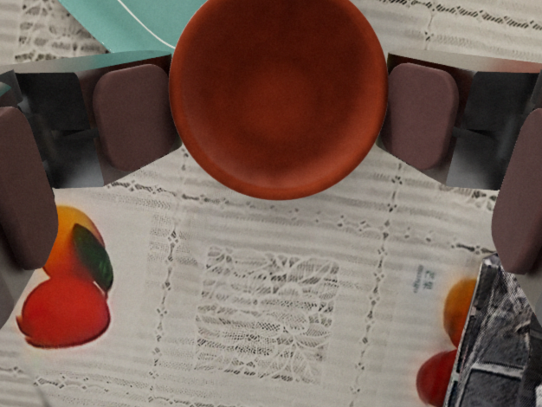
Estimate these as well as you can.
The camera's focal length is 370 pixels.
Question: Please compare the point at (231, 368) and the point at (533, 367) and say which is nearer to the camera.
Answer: the point at (533, 367)

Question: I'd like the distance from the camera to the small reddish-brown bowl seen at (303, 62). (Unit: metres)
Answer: 0.15 m

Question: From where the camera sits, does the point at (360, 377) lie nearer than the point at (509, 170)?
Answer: no

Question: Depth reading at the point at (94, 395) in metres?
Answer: 0.23 m

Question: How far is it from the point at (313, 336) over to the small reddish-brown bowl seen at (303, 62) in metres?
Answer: 0.16 m

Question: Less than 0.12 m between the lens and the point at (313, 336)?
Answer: no

